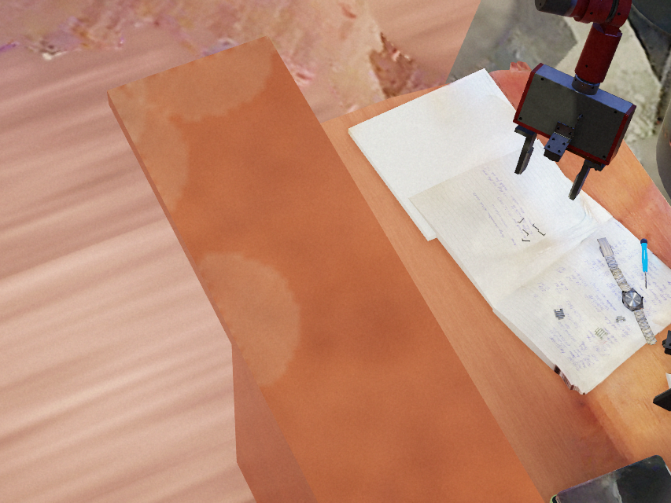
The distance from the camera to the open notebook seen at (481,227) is 2.3 m.
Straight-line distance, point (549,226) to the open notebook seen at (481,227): 0.1 m.
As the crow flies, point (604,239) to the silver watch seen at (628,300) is 0.1 m.
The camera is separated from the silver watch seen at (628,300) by 2.3 m.
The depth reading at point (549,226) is 2.3 m.
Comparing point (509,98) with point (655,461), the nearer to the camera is point (655,461).
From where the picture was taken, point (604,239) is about 2.3 m away.
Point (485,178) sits 2.4 m from the camera.
